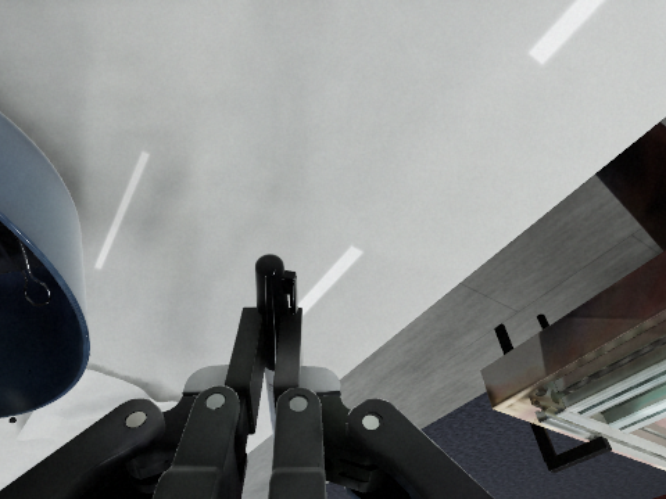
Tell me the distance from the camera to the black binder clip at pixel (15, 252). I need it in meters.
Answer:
0.186m
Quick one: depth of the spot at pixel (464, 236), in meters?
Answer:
0.214m
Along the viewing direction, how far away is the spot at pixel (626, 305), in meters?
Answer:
0.476m
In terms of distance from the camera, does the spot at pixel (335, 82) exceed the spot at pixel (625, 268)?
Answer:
no
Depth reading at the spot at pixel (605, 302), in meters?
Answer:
0.497m
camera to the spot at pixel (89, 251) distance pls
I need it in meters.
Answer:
0.212m
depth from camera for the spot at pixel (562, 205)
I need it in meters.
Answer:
1.287m
